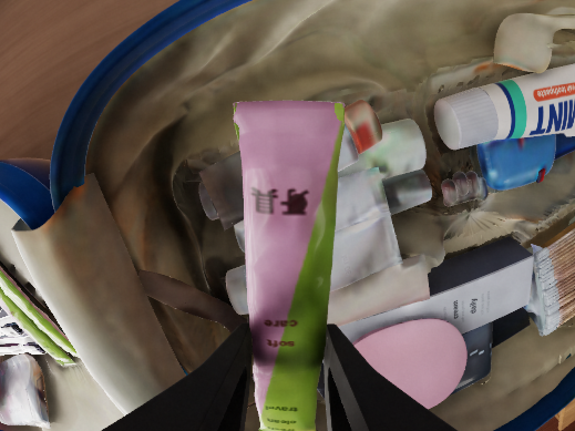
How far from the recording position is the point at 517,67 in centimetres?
17.2

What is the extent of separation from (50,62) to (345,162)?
0.252m

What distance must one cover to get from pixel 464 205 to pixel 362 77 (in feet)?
0.387

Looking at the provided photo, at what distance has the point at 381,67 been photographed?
7.67 inches

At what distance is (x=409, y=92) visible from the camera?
0.186 m

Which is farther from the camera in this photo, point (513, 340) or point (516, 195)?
point (513, 340)

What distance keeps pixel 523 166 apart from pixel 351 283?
15.4cm

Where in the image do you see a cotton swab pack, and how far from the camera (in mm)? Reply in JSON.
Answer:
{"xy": [572, 263], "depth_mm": 182}

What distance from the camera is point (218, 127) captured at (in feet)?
0.617

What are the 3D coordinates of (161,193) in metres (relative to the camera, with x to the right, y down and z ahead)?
(-0.085, -0.015, 0.208)

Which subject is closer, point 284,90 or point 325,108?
point 325,108

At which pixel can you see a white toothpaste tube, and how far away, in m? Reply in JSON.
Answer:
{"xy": [532, 106], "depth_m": 0.166}

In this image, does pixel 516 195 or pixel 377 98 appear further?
pixel 516 195

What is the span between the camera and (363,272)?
7.10 inches

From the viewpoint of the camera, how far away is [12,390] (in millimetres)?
248

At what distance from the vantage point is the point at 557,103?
0.165 m

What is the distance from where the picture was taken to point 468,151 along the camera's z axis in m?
0.206

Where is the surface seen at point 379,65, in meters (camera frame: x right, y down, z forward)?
(0.061, -0.099, 0.195)

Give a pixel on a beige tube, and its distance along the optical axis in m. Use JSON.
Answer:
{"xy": [409, 279], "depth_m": 0.186}

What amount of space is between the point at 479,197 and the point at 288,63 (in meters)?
0.161
